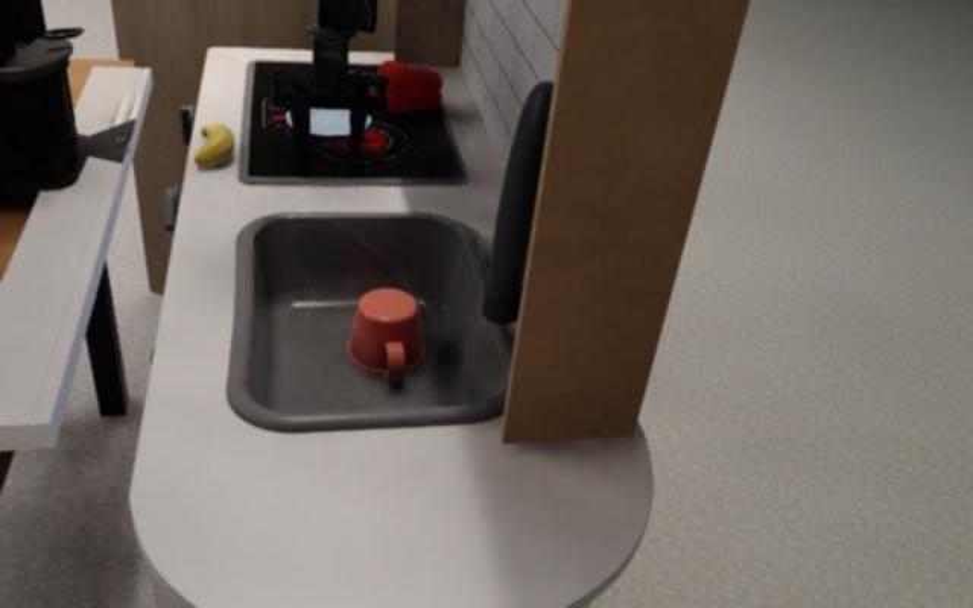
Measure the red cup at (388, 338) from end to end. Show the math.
Actual size: about 6.2 cm
Edges: (380, 372), (400, 290)
Apparent size = sqrt((400 - 380)^2 + (372 - 290)^2) = 84 px
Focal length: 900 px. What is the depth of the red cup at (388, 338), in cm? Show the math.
Depth = focal length * actual size / apparent size = 900 * 6.2 / 84 = 66.4 cm
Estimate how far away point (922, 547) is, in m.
1.240
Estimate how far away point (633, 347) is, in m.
0.491
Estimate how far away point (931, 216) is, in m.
2.103
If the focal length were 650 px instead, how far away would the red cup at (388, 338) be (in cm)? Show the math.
Depth = focal length * actual size / apparent size = 650 * 6.2 / 84 = 48.0 cm
